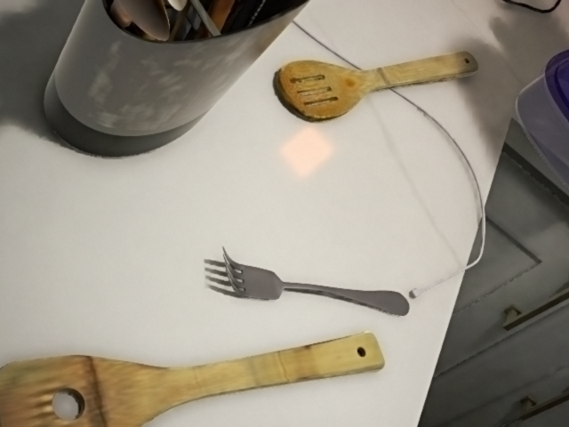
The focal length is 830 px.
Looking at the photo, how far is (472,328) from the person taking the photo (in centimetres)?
119.8

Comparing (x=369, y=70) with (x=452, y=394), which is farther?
(x=452, y=394)

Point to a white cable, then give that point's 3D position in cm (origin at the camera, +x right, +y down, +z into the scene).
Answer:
(412, 294), at (10.7, 6.7, 69.6)

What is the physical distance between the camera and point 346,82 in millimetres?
785

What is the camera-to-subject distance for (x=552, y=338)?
115.7 centimetres

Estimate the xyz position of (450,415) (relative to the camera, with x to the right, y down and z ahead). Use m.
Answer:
(0.270, 0.329, 1.352)

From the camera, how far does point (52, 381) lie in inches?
19.31

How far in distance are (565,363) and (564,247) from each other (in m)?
0.223

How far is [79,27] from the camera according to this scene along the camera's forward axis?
0.519 m

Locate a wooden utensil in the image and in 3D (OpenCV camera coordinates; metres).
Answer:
[122, 382], at (-0.099, 0.104, 0.513)

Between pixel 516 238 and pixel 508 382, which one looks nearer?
pixel 516 238

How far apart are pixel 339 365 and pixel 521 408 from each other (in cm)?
77.2

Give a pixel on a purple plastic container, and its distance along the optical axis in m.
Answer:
(563, 164), 0.909 m

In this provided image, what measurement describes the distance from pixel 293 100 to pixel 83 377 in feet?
1.079

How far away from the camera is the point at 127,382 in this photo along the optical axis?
1.690ft

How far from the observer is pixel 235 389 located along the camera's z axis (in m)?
0.554

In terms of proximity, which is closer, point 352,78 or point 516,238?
point 352,78

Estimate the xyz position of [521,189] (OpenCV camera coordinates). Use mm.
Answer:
(288, -30, 1009)

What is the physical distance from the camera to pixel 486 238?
108.4 cm

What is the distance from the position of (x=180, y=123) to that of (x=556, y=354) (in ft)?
2.568
